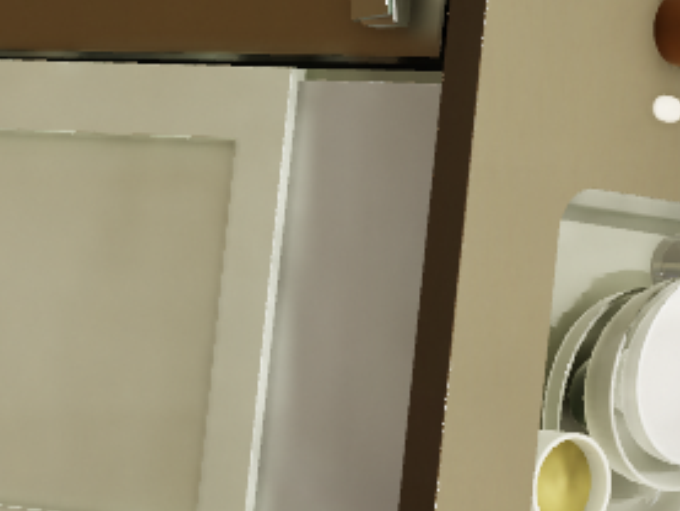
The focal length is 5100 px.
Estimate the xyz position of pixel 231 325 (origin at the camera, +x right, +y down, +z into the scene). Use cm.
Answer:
(-8.3, 5.4, 391.9)

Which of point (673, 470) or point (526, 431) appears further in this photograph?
point (673, 470)

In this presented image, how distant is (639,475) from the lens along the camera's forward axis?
404.9 cm

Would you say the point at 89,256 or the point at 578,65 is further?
the point at 89,256

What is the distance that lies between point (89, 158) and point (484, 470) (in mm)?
499

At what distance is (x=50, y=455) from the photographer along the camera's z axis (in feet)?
13.369

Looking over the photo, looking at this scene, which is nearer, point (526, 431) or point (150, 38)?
point (526, 431)

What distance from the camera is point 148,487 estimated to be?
398.3 cm

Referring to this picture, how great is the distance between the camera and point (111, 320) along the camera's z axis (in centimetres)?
403.6

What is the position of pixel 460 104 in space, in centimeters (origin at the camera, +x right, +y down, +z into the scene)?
(8.9, -11.1, 375.3)

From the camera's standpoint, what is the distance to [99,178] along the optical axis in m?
4.065

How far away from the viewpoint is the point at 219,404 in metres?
3.920

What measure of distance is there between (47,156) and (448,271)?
496mm

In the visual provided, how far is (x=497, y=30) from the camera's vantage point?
3752 millimetres

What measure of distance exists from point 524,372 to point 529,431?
45 mm

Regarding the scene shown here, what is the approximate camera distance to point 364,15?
3.820 metres

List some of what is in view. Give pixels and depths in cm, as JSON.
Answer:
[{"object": "cabinet door", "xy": [111, 401], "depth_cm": 402.6}]

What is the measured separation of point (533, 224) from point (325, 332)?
0.615ft
